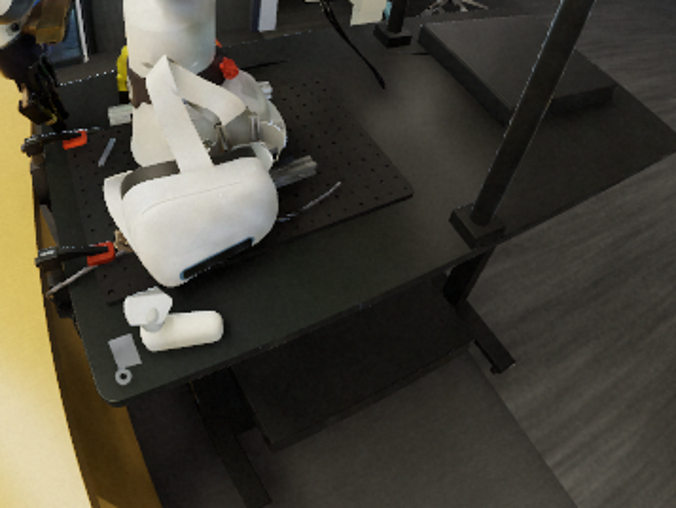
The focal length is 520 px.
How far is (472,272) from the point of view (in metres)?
1.60

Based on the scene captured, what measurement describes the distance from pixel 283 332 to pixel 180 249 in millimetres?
153

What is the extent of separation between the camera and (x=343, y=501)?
4.665 feet

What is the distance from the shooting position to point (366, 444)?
5.038ft

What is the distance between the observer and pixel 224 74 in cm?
60.3

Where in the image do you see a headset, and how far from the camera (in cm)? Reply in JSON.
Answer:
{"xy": [197, 217], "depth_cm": 53.8}

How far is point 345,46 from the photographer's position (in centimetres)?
98.6

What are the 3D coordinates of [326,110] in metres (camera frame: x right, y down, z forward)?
(-0.021, -0.236, 0.841)

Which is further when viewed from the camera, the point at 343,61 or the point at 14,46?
the point at 343,61

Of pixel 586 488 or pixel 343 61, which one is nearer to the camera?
pixel 343 61

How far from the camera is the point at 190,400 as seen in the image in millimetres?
1552

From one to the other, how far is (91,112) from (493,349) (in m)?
1.40

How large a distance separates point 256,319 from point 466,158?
1.450ft

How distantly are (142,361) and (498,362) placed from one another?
1338 mm

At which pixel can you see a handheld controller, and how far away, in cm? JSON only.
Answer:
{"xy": [144, 306], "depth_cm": 53.0}

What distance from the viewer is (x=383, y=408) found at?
161.2cm

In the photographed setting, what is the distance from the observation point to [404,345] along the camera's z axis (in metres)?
1.53

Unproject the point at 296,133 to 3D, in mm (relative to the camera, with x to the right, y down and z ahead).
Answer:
(-67, -186, 796)
